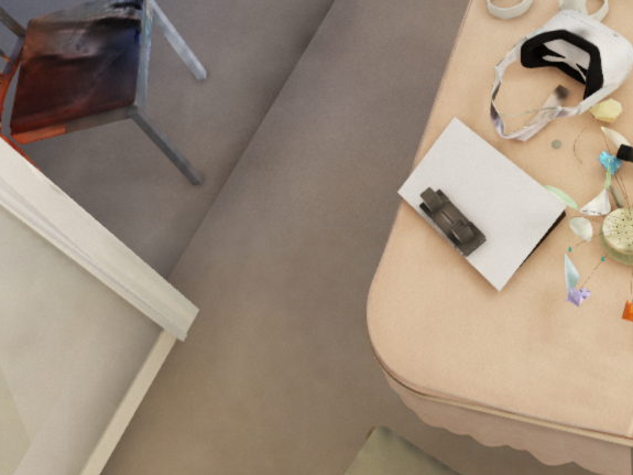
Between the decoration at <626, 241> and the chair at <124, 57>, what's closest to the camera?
the decoration

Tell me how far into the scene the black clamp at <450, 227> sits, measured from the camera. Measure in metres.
1.55 metres

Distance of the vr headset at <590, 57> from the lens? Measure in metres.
1.59 metres

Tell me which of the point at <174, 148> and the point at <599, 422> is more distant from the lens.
the point at <174, 148>

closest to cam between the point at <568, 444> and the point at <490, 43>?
the point at <568, 444>

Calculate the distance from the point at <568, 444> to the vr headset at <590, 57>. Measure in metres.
0.67 metres

